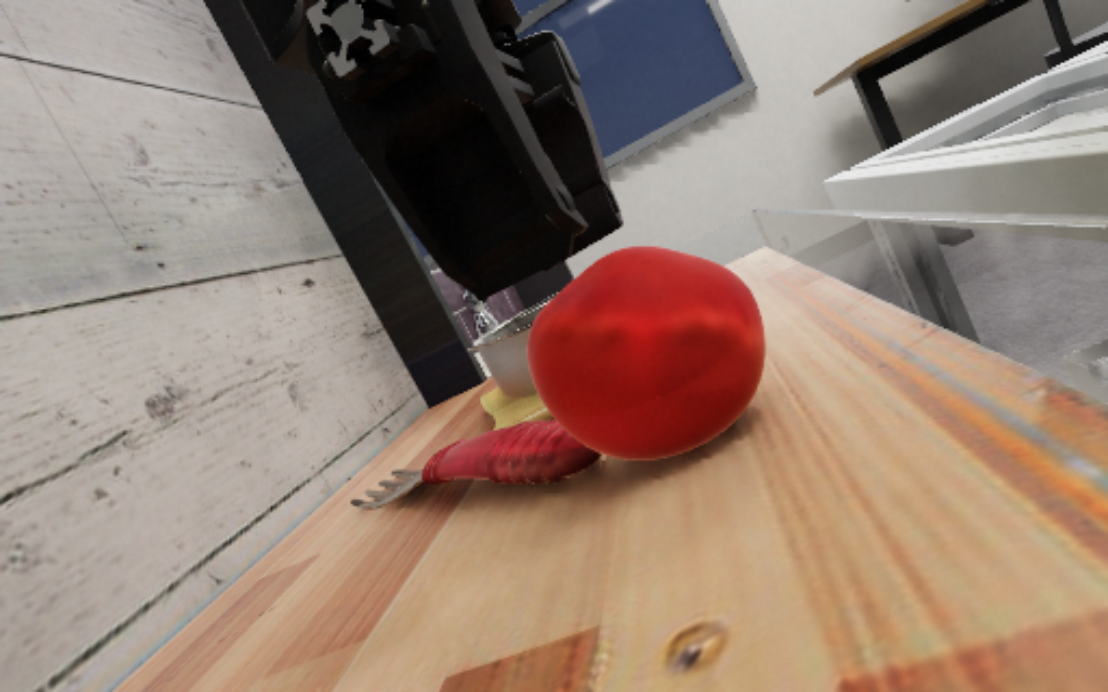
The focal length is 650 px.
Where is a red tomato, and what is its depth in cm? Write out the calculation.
Pixel: (641, 314)
Endpoints: (569, 434), (731, 272)
Size in the image = √((731 - 569)² + (434 - 272)²) = 229 px
Actual size ≈ 5.2 cm
Depth = focal length × actual size / size in the image = 650 × 5.2 / 229 = 14.8 cm
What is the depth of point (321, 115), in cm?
42.1
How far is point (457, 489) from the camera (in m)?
0.221
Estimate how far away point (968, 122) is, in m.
0.597
